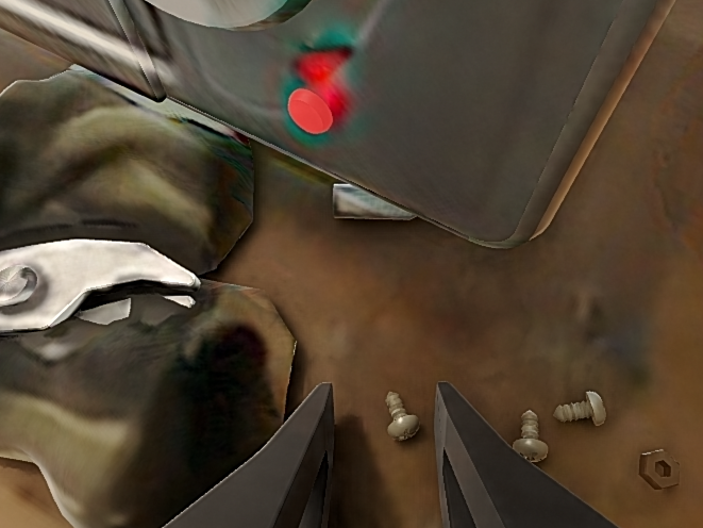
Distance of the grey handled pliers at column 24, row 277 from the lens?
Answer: 12.0 cm
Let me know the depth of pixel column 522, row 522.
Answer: 5.8 cm
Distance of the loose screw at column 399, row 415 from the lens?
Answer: 11.5 cm
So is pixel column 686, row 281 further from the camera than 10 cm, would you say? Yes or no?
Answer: yes
